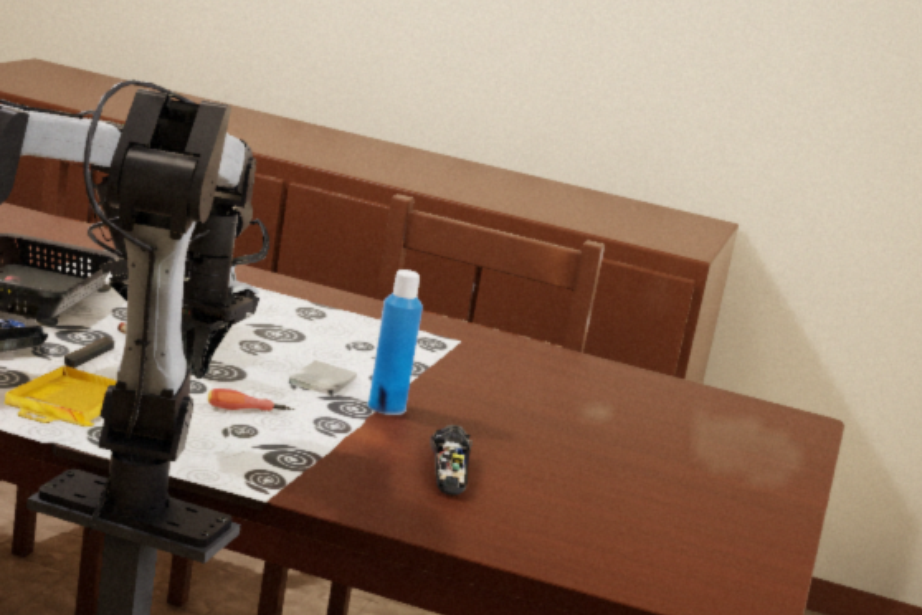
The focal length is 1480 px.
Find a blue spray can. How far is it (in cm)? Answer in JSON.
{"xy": [384, 377], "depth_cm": 196.7}
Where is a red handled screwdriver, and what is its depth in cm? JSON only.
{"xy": [222, 399], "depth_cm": 188.8}
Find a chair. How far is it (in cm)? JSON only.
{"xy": [587, 266], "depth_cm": 258.7}
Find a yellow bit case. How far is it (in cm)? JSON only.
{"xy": [40, 394], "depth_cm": 183.5}
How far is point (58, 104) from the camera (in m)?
3.217
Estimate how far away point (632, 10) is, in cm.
327.9
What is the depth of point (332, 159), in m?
3.188
